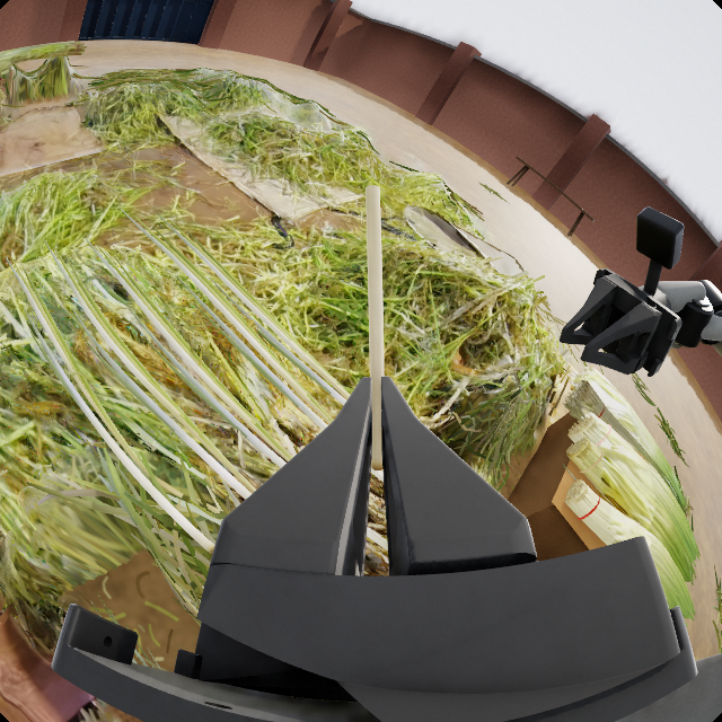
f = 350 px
**Question:** If you measured from the camera, would the spot at pixel column 86, row 308 or the spot at pixel column 476, row 348 be closer? Reply in plain English.
**Answer:** The spot at pixel column 86, row 308 sits closer.

**Question:** How far would I have to move to get from the spot at pixel column 496, row 411 to the spot at pixel column 386, row 328 in a straight line? Reply in plain English.
**Answer:** Looks like 28.3 cm.

**Question:** How far into the scene is the spot at pixel column 386, row 328, counting from the camera? Reply in plain English.
**Answer:** The camera is 72.7 cm from the spot at pixel column 386, row 328.

**Question:** Give me the depth of the spot at pixel column 148, row 486. Reply in plain English.
**Answer:** I'd estimate 21.1 cm.

**Question:** I'd like the distance from the camera to the spot at pixel column 496, row 411. Reply in plain English.
**Answer:** Close to 60.7 cm.

**Question:** Calculate the distance from the spot at pixel column 148, row 486 to the spot at pixel column 123, row 475. Reply in plain English.
**Answer:** Best guess: 3.1 cm.

